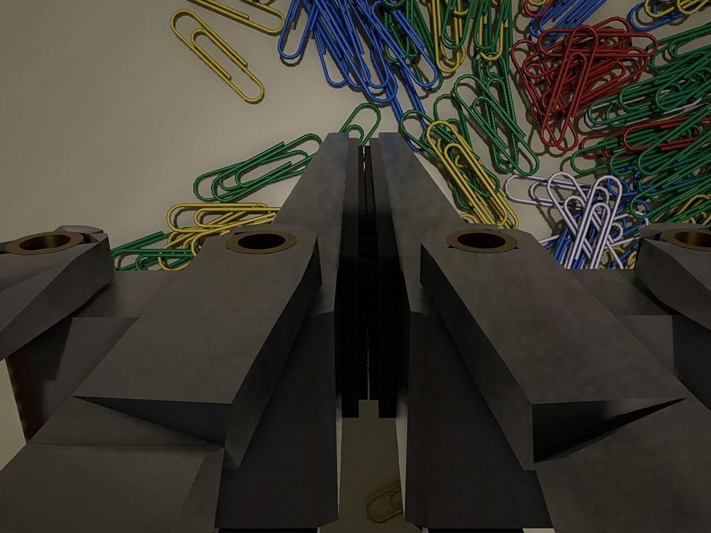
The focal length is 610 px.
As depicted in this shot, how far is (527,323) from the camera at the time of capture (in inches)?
1.47

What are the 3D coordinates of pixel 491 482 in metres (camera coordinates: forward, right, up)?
(0.055, 0.012, -0.019)

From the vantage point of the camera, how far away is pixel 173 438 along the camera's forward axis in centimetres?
2.9

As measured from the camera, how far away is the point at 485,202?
6.29 inches

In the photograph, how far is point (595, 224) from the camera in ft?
0.506

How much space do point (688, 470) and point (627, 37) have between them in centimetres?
16.2

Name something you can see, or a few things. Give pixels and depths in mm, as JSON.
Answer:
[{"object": "yellow paper clip", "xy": [254, 204], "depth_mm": 157}, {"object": "green paper clip", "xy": [685, 122], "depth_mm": 152}]

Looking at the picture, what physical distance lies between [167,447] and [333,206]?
0.173ft

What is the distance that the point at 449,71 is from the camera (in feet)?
0.526

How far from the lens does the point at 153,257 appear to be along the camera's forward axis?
0.162 metres

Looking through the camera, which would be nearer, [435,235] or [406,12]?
[435,235]

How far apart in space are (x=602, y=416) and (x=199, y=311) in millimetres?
24

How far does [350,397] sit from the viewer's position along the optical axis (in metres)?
0.069

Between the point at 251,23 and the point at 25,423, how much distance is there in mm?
133

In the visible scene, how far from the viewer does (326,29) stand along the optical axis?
0.161 metres

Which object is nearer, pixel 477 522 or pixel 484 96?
pixel 477 522

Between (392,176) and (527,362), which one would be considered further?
(392,176)

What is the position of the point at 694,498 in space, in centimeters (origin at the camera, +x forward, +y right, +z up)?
(2.4, 1.3, -0.9)
